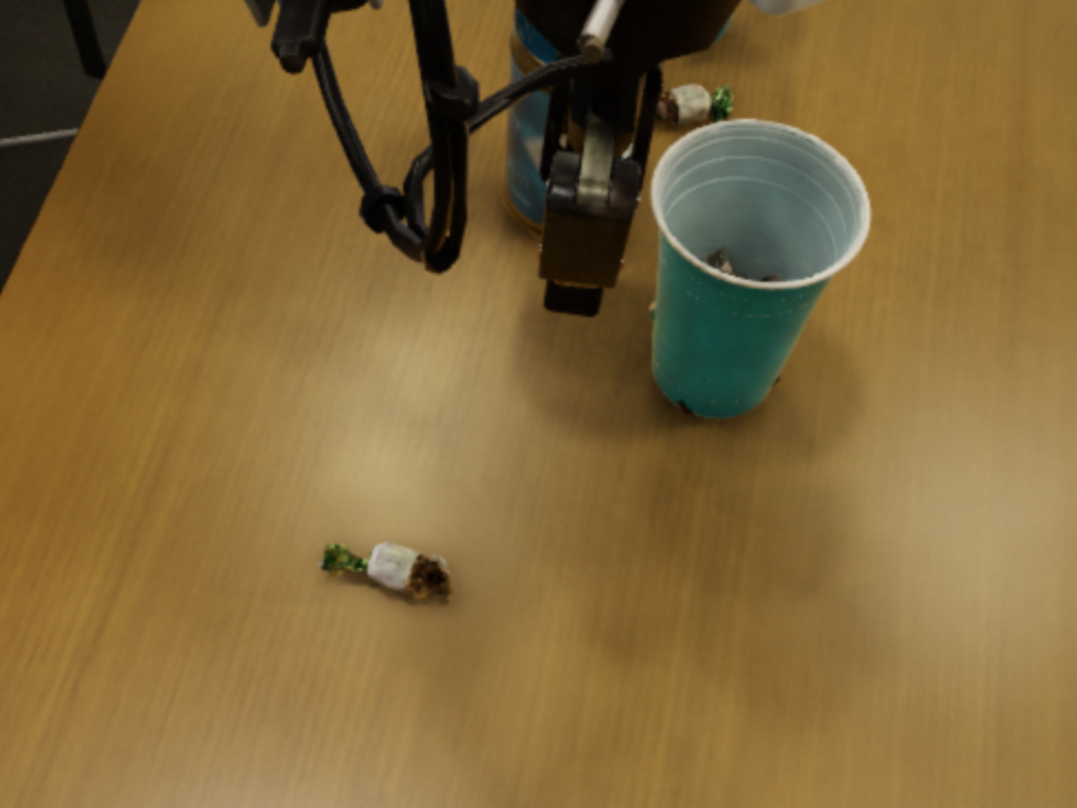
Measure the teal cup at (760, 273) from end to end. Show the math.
Actual span ≈ 13.0 cm
Endpoints: (758, 121), (762, 400)
Span in pixels = √((762 - 758)² + (400 - 121)²) = 279 px
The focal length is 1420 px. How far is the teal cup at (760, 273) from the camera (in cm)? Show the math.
Distance = focal length · actual span / span in pixels = 1420 · 13.0 / 279 = 66.2 cm
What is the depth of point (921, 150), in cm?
80.0
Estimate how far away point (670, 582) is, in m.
0.66
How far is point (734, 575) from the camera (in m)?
0.66
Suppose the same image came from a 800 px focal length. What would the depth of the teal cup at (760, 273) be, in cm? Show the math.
Distance = focal length · actual span / span in pixels = 800 · 13.0 / 279 = 37.3 cm
